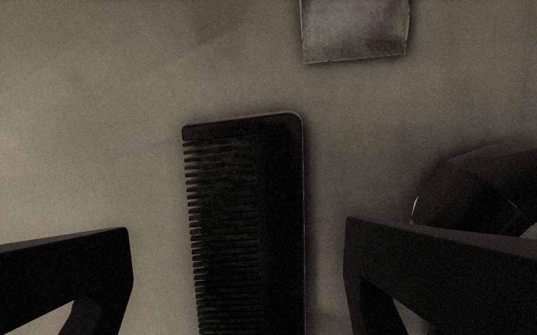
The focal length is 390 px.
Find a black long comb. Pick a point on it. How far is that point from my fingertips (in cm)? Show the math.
Where the fingertips would meet: at (236, 251), depth ≈ 8.4 cm
Black long comb: at (245, 217), depth ≈ 10.0 cm
Ahead = object depth - fingertip depth = 10.0 - 8.4 = 1.6 cm
Right of the fingertips ≈ 0.1 cm
Down from the fingertips ≈ -0.5 cm
Total distance = √(ahead² + right² + down²) = √(1.6² + 0.1² + (-0.5)²) = 1.7 cm
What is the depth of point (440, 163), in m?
0.100
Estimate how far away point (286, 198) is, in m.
0.098
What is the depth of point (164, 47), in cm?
9.2
